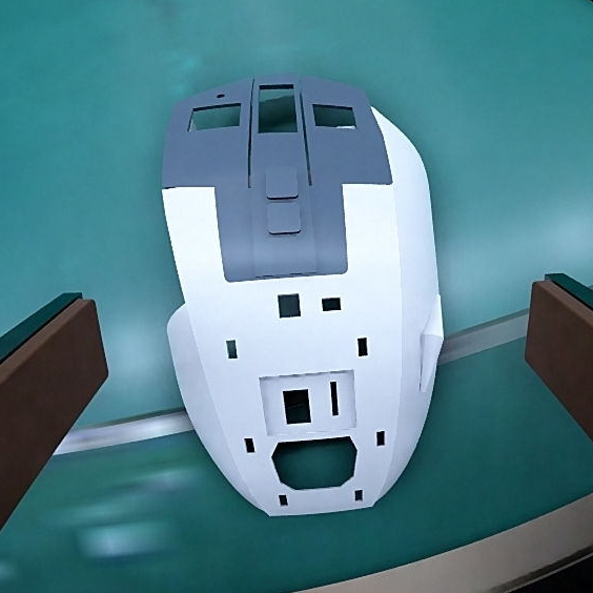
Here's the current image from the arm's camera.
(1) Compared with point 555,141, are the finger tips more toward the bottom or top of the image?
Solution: bottom
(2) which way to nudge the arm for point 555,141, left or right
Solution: right
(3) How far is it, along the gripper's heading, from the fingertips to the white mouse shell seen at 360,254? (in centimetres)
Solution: 1.5
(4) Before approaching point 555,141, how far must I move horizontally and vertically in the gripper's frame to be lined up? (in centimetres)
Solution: 7.4 to the right and 3.2 up
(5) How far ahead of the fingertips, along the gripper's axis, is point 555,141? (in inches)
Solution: 2.6
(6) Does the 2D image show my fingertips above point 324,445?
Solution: yes
